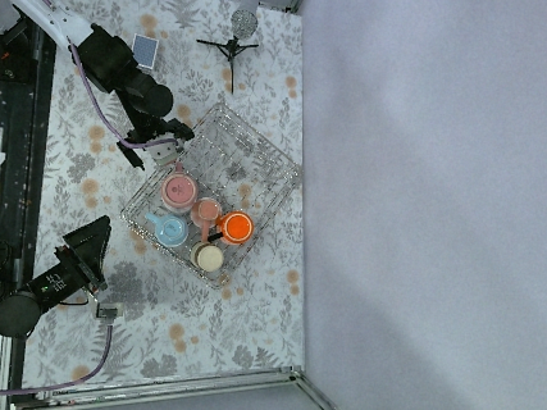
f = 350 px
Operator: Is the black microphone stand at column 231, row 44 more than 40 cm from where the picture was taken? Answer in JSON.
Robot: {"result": true}
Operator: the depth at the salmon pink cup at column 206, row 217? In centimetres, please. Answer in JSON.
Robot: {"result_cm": 86.6}
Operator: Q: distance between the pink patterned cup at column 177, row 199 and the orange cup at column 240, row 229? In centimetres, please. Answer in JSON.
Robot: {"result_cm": 17.6}
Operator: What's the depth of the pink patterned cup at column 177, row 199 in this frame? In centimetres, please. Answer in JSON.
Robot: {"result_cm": 84.1}
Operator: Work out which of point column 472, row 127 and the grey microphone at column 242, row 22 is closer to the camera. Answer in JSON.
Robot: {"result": "point column 472, row 127"}
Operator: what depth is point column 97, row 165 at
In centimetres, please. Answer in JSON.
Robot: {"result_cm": 93.4}
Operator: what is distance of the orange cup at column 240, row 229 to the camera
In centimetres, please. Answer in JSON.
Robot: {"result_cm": 90.5}
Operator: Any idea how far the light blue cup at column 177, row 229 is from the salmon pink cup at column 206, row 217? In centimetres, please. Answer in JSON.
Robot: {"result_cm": 7.7}
